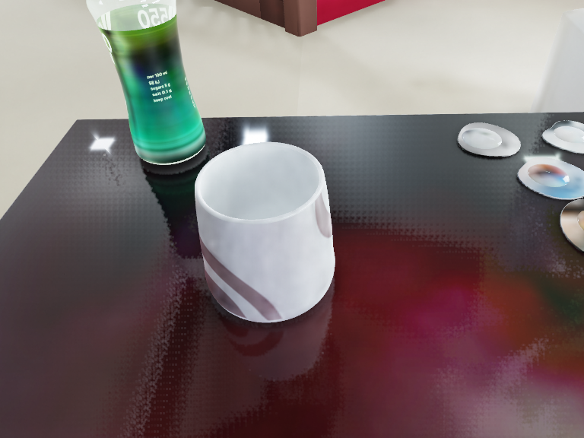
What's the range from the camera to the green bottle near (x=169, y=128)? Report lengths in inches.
Roughly 16.9 in from the viewpoint.
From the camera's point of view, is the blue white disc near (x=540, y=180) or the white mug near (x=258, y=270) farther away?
I think the blue white disc.
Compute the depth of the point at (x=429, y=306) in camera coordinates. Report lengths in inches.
Depth: 12.5 in.
